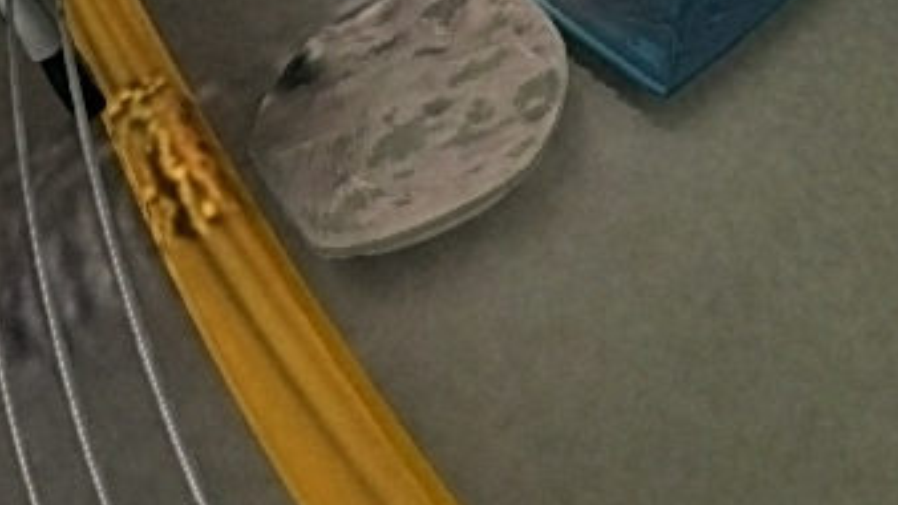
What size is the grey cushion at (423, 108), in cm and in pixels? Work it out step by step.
True span ≈ 12.2 cm
Edges: (271, 188), (560, 37)
Apparent span = √((560 − 271)² + (188 − 37)²) = 326 px
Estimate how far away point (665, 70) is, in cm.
24.7
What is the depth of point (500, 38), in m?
0.243
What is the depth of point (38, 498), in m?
0.088
